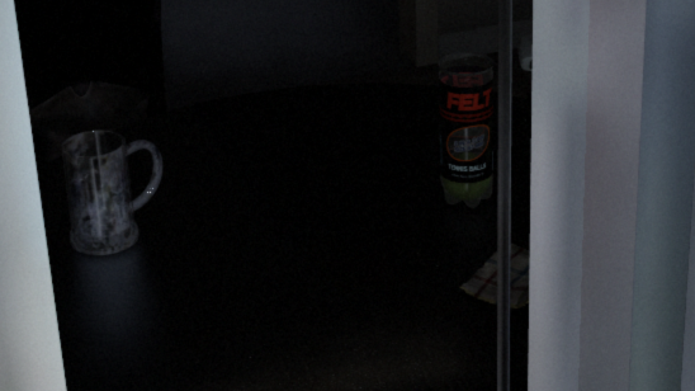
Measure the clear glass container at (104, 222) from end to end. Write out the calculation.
Physical size: about 16.7 cm
Endpoints: (112, 131), (112, 253)
Size in pixels = 253 - 131 = 122 px
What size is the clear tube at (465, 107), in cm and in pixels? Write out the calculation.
Physical size: about 21.4 cm
Endpoints: (465, 52), (465, 204)
Size in pixels = 204 - 52 = 152 px
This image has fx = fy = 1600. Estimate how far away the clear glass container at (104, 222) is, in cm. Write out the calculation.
Distance = focal length * physical size / size in pixels = 1600 * 16.7 / 122 = 219.0 cm
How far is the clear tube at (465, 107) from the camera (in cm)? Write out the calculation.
Distance = focal length * physical size / size in pixels = 1600 * 21.4 / 152 = 225.3 cm
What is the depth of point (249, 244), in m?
2.190
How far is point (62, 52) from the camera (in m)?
3.856
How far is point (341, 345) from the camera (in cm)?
195.3
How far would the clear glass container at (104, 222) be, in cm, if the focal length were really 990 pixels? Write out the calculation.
Distance = focal length * physical size / size in pixels = 990 * 16.7 / 122 = 135.5 cm
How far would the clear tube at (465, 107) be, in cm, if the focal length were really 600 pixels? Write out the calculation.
Distance = focal length * physical size / size in pixels = 600 * 21.4 / 152 = 84.5 cm
